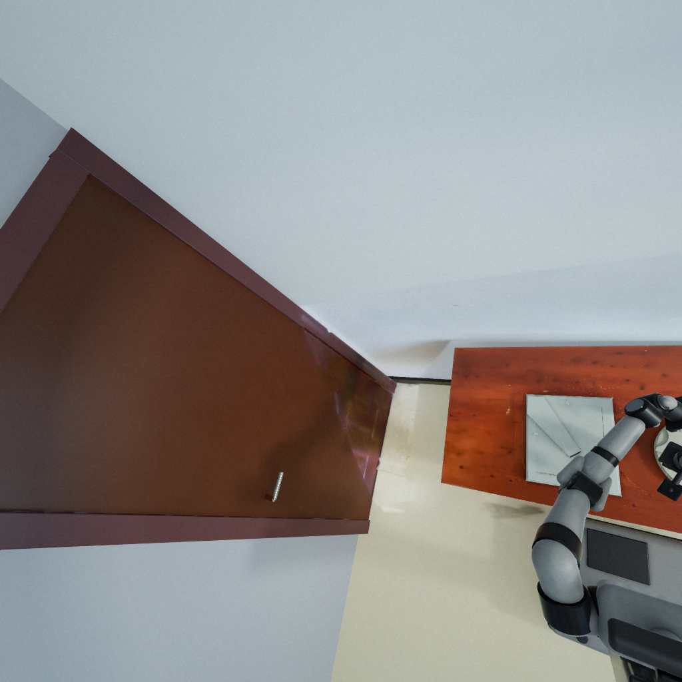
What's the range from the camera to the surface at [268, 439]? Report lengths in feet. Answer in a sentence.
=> The surface at [268, 439] is at a depth of 4.9 ft.
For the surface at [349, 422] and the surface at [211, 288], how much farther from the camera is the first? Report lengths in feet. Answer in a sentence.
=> Measured from the camera, the surface at [349, 422] sits behind the surface at [211, 288] by 2.5 ft.
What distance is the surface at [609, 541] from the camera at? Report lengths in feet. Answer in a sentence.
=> The image puts the surface at [609, 541] at a depth of 4.7 ft.
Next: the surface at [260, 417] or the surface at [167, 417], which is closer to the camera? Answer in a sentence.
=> Of the surface at [260, 417] and the surface at [167, 417], the one in front from the camera's view is the surface at [167, 417].
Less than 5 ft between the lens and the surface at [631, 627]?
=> Yep.
